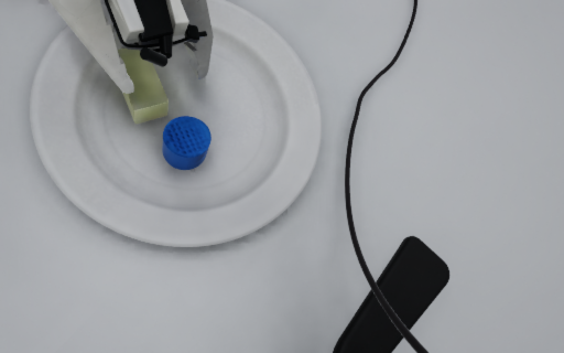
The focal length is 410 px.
What's the z-distance of the spot at x=313, y=68 from the camera?
Answer: Roughly 0.30 m
How far are the black cable near x=383, y=305 and the spot at x=154, y=167 from each other?
Answer: Roughly 0.15 m
Could you work out the distance between the blue cylinder near x=192, y=131 and the spot at x=125, y=77?
Answer: Roughly 0.05 m
what depth is the spot at x=125, y=77 at
Answer: Roughly 0.20 m
dist the spot at x=0, y=30 to the spot at x=147, y=9?
Answer: Roughly 0.16 m
